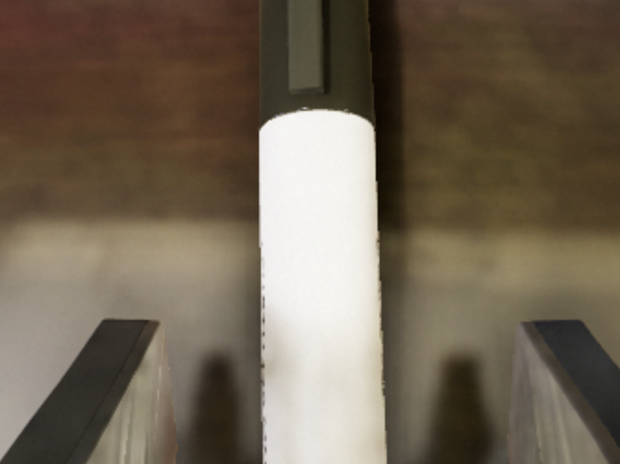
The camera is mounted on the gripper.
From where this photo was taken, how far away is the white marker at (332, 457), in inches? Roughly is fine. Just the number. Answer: 3
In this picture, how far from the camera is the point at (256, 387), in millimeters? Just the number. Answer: 100
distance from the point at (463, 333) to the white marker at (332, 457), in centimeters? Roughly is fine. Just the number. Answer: 3
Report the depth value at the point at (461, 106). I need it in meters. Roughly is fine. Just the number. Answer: 0.11
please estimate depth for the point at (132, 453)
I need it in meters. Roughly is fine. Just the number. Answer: 0.06
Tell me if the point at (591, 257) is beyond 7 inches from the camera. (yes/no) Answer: No
